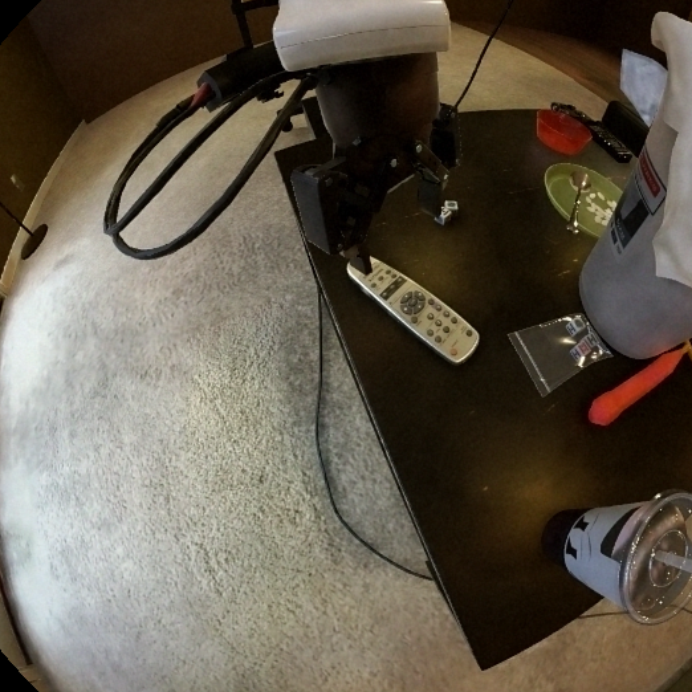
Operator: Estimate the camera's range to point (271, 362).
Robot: 31.0 inches
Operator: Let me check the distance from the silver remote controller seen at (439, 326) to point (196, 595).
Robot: 31.5 inches
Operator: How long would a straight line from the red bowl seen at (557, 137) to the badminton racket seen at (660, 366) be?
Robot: 17.4 inches
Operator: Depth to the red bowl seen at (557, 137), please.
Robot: 16.8 inches
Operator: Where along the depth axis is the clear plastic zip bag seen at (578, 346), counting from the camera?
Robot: 11.6 inches
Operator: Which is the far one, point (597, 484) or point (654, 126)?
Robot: point (597, 484)
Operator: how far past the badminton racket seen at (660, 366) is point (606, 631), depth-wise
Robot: 5.2 inches
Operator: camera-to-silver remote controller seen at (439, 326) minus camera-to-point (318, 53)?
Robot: 9.5 inches
